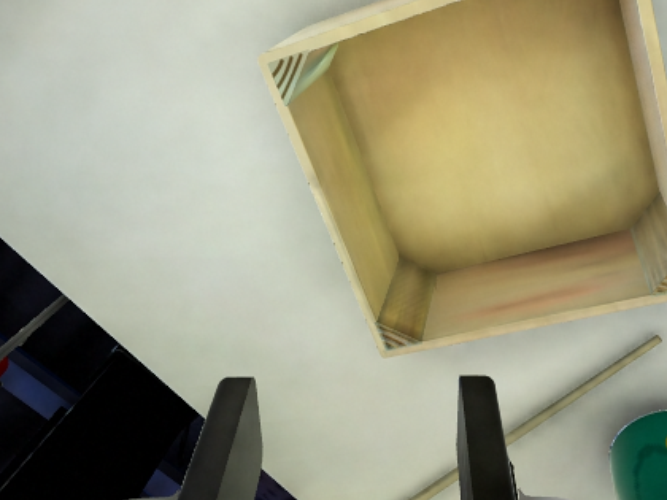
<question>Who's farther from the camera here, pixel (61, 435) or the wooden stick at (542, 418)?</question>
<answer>pixel (61, 435)</answer>
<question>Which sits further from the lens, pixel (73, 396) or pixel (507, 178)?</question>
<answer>pixel (73, 396)</answer>
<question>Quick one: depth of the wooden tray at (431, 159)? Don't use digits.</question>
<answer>three hundred ten millimetres</answer>
